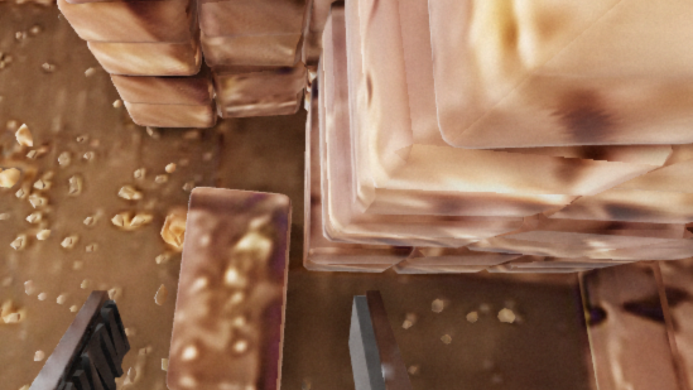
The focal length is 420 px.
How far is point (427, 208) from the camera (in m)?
0.08
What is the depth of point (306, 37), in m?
0.12
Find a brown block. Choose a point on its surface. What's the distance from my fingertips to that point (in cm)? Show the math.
Where the fingertips would meet: pixel (237, 319), depth ~ 11.5 cm
Brown block: pixel (217, 359), depth ~ 10.6 cm
Forward = object depth - fingertip depth = 10.6 - 11.5 = -0.9 cm
Right of the fingertips ~ -0.4 cm
Down from the fingertips ~ 0.7 cm
Total distance = sqrt(forward**2 + right**2 + down**2) = sqrt((-0.9)**2 + (-0.4)**2 + 0.7**2) = 1.2 cm
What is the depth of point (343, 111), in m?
0.09
